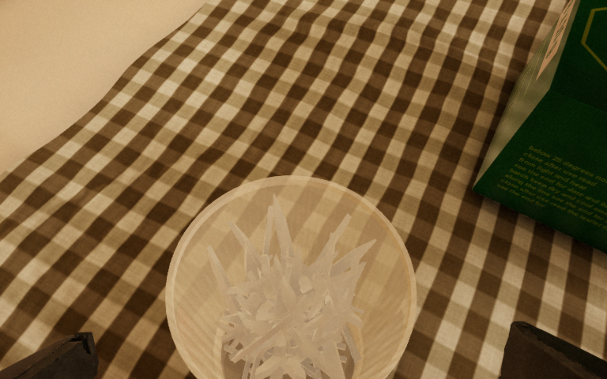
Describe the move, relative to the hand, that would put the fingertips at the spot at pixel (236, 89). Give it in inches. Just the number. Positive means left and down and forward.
(1.5, -0.7, 7.7)
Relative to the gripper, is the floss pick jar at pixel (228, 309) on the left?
Yep
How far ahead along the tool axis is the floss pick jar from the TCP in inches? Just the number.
0.6
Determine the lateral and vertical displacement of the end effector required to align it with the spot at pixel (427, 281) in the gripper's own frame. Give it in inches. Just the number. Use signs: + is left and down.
(-2.3, 2.0)
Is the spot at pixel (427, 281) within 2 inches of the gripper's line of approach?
Nope
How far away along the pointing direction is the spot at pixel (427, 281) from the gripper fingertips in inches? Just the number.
3.7
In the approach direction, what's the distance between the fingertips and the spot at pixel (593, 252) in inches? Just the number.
4.2
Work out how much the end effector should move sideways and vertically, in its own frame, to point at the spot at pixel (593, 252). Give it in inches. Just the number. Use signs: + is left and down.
(-5.6, 1.7)
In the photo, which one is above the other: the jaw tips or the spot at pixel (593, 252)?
The spot at pixel (593, 252)
